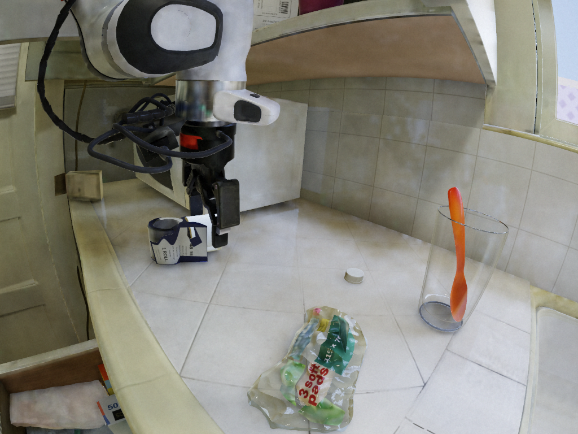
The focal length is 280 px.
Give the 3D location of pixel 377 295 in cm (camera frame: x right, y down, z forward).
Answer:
(11.6, 10.3, 33.9)

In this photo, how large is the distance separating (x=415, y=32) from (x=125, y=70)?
1.045 feet

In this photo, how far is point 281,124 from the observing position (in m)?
0.591

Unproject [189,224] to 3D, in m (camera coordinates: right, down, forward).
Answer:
(-0.135, 0.010, 0.361)

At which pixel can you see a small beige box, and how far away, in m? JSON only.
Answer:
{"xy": [89, 187], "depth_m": 0.569}

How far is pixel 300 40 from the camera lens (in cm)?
35.7

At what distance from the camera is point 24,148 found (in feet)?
2.026

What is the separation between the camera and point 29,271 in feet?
2.333

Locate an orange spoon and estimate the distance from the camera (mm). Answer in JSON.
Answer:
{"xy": [457, 212], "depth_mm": 281}

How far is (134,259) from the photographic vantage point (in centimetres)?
36.6

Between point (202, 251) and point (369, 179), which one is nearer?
point (202, 251)

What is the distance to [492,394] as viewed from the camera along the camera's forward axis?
0.570 ft

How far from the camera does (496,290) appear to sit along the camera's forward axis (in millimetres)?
348

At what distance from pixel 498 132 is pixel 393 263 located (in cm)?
30.9

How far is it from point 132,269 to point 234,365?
0.707 feet

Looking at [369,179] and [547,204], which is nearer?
[547,204]

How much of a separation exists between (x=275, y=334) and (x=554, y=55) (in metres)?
0.680

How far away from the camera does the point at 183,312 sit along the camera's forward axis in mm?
275

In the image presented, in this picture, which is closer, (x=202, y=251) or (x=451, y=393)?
(x=451, y=393)

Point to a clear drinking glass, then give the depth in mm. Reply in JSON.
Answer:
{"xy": [456, 286], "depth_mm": 241}
